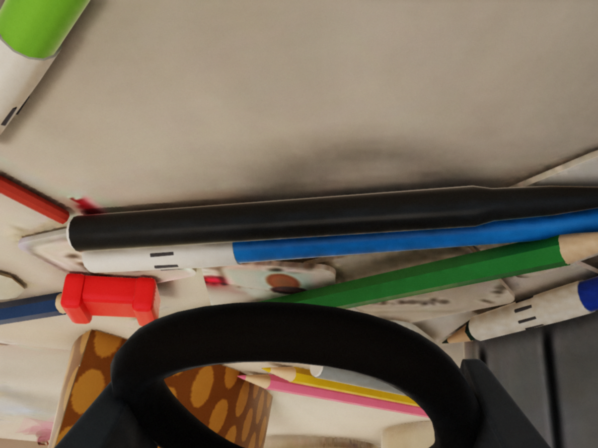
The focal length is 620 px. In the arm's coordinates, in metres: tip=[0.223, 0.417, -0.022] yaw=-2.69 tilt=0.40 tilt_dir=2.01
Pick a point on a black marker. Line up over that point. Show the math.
Black marker: pixel (410, 207)
Going straight down, the gripper lands at: (309, 148)
Error right in the picture: about 0.021 m
Error up in the picture: about -0.010 m
Picture right, in the arm's axes = (cos(yaw), sin(yaw)) = (cos(-2.69), sin(-2.69)) = (-0.900, -0.436)
Picture up, in the arm's axes = (-sin(yaw), cos(yaw)) = (0.436, -0.900)
Move = error right * picture right + error up * picture up = 0.021 * (-0.900, -0.436) + (-0.010) * (0.436, -0.900) = (-0.023, 0.000) m
New position = tip + move = (0.223, 0.417) + (-0.023, 0.000) = (0.200, 0.417) m
Length of the move = sqrt((-0.023)^2 + 0.000^2) = 0.023 m
Lined up before the move (within 0.02 m)? 0.023 >= 0.02, so no
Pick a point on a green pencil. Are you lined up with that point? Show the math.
Green pencil: pixel (511, 262)
Going straight down, the gripper lands at: (309, 148)
Error right in the picture: about 0.046 m
Error up in the picture: about -0.022 m
Picture right, in the arm's axes = (cos(yaw), sin(yaw)) = (cos(-2.69), sin(-2.69)) = (-0.900, -0.436)
Picture up, in the arm's axes = (-sin(yaw), cos(yaw)) = (0.436, -0.900)
Move = error right * picture right + error up * picture up = 0.046 * (-0.900, -0.436) + (-0.022) * (0.436, -0.900) = (-0.051, 0.000) m
New position = tip + move = (0.223, 0.417) + (-0.051, 0.000) = (0.172, 0.417) m
Length of the move = sqrt((-0.051)^2 + 0.000^2) = 0.051 m
Lined up (within 0.02 m)? 0.051 >= 0.02, so no
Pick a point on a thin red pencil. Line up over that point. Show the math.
Thin red pencil: pixel (49, 209)
Going straight down, the gripper lands at: (309, 148)
Error right in the picture: about -0.062 m
Error up in the picture: about -0.022 m
Picture right, in the arm's axes = (cos(yaw), sin(yaw)) = (cos(-2.69), sin(-2.69)) = (-0.900, -0.436)
Picture up, in the arm's axes = (-sin(yaw), cos(yaw)) = (0.436, -0.900)
Move = error right * picture right + error up * picture up = -0.062 * (-0.900, -0.436) + (-0.022) * (0.436, -0.900) = (0.046, 0.047) m
New position = tip + move = (0.223, 0.417) + (0.046, 0.047) = (0.269, 0.464) m
Length of the move = sqrt(0.046^2 + 0.047^2) = 0.066 m
Lined up before the move (within 0.02 m)? 0.066 >= 0.02, so no
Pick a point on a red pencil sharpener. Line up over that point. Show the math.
Red pencil sharpener: pixel (73, 300)
Going straight down, the gripper lands at: (309, 148)
Error right in the picture: about -0.068 m
Error up in the picture: about -0.059 m
Picture right, in the arm's axes = (cos(yaw), sin(yaw)) = (cos(-2.69), sin(-2.69)) = (-0.900, -0.436)
Picture up, in the arm's axes = (-sin(yaw), cos(yaw)) = (0.436, -0.900)
Move = error right * picture right + error up * picture up = -0.068 * (-0.900, -0.436) + (-0.059) * (0.436, -0.900) = (0.035, 0.083) m
New position = tip + move = (0.223, 0.417) + (0.035, 0.083) = (0.258, 0.500) m
Length of the move = sqrt(0.035^2 + 0.083^2) = 0.090 m
Lined up before the move (within 0.02 m)? 0.090 >= 0.02, so no
